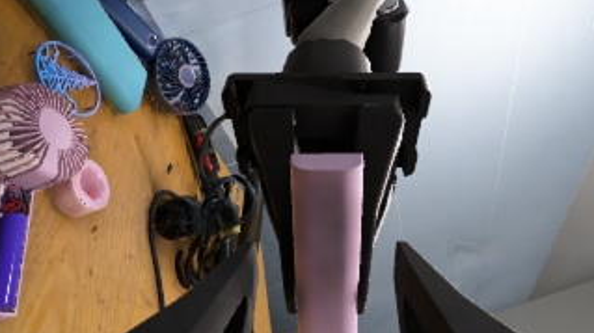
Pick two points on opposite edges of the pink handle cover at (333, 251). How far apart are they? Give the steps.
Physical span ≈ 2.2 cm
Edges: (294, 251), (359, 251)
Apparent span = 359 - 294 = 65 px
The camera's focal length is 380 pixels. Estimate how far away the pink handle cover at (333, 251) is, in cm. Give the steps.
Distance = focal length * physical span / apparent span = 380 * 2.2 / 65 = 12.9 cm
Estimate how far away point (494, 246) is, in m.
1.409
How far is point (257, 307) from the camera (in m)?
0.649
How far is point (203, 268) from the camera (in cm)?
43.0
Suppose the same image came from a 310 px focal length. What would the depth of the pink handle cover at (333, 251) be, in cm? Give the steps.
Distance = focal length * physical span / apparent span = 310 * 2.2 / 65 = 10.5 cm
